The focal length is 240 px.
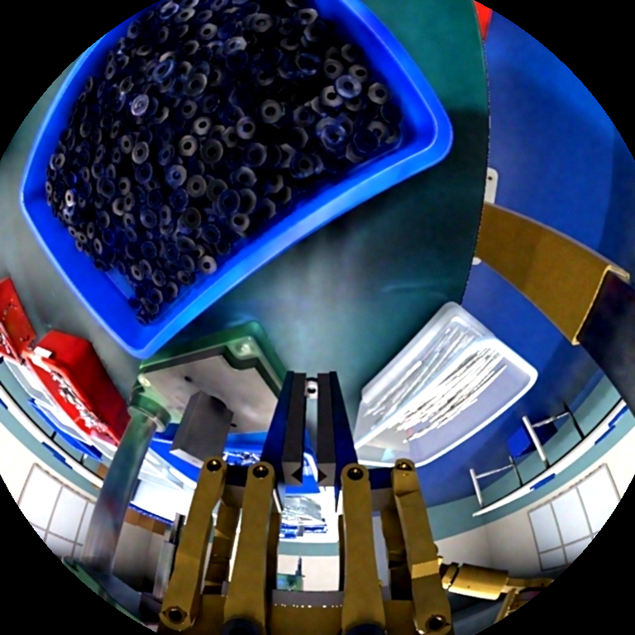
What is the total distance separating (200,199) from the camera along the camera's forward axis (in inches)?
5.39

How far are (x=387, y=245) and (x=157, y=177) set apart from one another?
0.551 ft

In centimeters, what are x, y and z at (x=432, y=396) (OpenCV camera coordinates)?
(10.8, 7.4, 20.4)

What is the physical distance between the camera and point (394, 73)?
3.06 inches

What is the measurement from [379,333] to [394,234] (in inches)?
3.59

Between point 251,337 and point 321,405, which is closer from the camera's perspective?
point 321,405

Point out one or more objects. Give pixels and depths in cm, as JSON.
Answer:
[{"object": "green hand press", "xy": [131, 457], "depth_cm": 18.0}, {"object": "grey metal block", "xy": [205, 422], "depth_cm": 19.7}]

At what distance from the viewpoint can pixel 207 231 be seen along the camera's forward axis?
138 millimetres

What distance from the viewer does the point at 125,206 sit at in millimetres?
123

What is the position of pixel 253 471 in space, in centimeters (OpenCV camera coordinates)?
(-2.3, 5.6, 7.4)

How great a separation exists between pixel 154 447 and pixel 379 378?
393 mm

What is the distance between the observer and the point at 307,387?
0.146 metres

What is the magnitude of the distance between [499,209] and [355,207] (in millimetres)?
556

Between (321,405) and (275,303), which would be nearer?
(321,405)

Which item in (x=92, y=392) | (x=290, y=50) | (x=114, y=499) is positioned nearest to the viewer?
(x=290, y=50)

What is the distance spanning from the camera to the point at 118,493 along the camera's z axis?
142mm

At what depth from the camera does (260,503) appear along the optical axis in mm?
61

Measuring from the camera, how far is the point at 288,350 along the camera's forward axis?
22.8 cm
